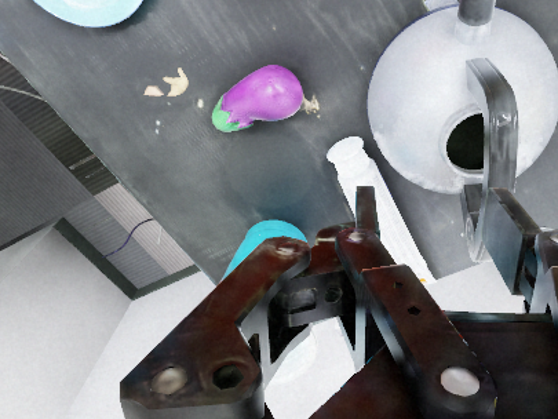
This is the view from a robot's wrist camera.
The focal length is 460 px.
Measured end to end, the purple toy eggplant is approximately 3 inches.
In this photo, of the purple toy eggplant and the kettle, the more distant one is the purple toy eggplant.
